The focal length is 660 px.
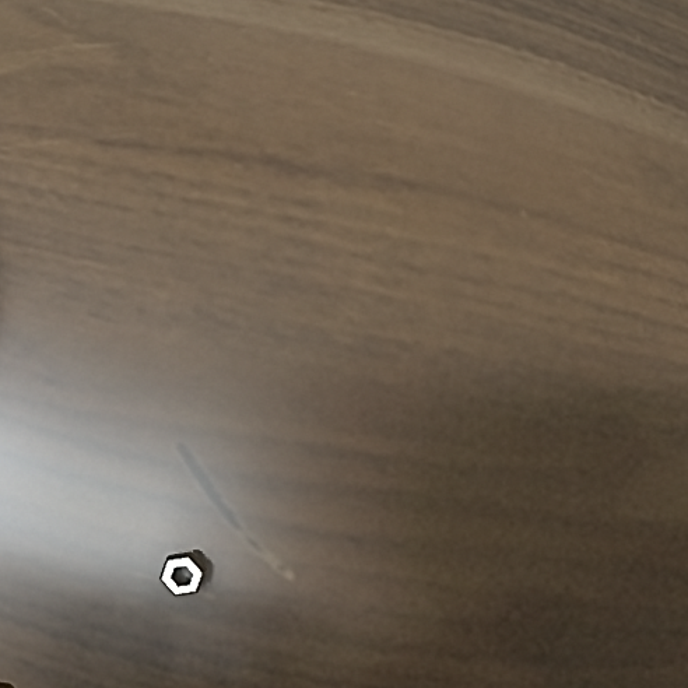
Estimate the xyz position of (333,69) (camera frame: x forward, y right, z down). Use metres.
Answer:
(0.152, -0.001, -0.067)

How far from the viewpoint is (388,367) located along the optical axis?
14.4cm

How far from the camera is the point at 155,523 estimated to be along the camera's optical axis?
13.4 cm

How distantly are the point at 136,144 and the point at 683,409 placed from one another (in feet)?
0.489

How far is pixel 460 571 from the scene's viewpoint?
141 mm

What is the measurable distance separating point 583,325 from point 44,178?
5.23 inches

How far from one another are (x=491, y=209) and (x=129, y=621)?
12.5cm

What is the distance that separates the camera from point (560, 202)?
0.154m

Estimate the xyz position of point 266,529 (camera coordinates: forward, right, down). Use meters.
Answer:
(0.137, -0.016, 0.040)

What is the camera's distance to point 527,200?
153mm

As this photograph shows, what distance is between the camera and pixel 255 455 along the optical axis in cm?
13.8

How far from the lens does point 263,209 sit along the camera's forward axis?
145 millimetres

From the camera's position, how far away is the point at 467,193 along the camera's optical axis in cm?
15.2

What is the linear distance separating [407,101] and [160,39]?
64 millimetres

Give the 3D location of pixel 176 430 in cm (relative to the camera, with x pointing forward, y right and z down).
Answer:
(13.7, -3.5, 1.9)

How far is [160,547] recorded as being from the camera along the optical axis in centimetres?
13.3
